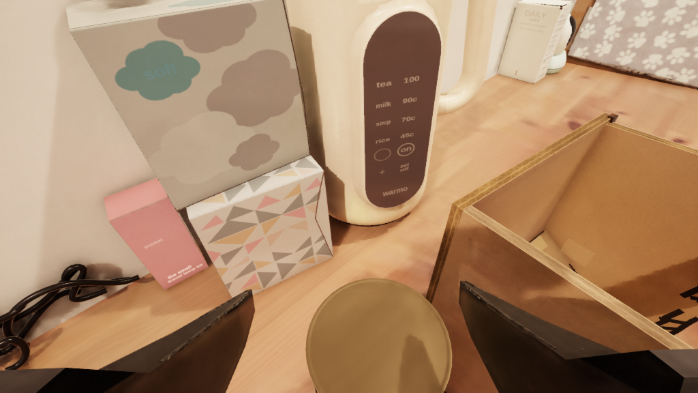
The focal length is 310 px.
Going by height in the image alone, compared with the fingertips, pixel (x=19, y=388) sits lower.
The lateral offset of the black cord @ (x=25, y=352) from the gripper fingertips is 28.3 centimeters left.
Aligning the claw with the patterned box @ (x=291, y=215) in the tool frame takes 5.7 centimeters left and 1.1 centimeters down.
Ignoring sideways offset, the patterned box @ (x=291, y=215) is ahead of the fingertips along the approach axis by 14.4 centimeters.
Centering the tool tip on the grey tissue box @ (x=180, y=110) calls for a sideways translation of 11.2 centimeters left.
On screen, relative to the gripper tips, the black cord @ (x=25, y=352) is lower.
